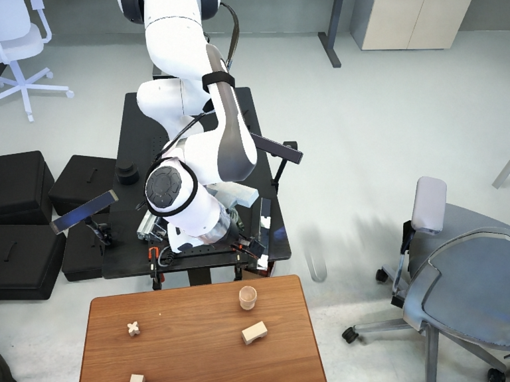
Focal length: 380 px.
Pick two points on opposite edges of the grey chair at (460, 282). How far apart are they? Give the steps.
True size ≈ 64.2 cm
Endpoints: (425, 355), (492, 218)
Apparent size = √((492 − 425)² + (355 − 218)²) = 153 px
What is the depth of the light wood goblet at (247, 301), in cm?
107.7
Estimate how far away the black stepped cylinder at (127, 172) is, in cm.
143.2
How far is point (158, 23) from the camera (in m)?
0.694
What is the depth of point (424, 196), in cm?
129.2
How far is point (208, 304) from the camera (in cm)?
107.1
